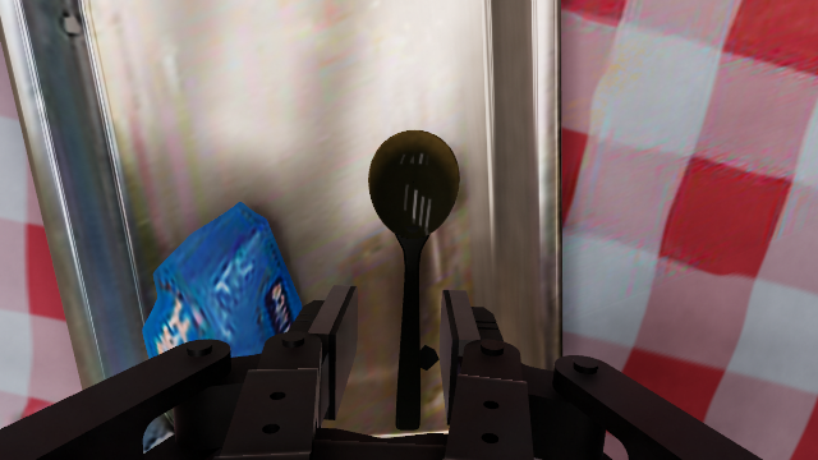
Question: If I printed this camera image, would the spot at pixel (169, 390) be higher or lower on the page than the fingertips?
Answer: Lower

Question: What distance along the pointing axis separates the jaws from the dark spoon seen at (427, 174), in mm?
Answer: About 64 mm

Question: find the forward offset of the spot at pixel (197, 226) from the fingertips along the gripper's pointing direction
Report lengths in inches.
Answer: About 2.7 in

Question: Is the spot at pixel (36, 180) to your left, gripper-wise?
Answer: Yes

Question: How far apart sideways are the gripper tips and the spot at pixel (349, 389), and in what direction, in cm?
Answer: 2.4 cm left

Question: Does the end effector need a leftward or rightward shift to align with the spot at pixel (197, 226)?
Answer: Left

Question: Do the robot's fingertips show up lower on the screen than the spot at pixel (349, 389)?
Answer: No

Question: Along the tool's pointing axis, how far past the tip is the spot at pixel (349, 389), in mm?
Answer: About 70 mm

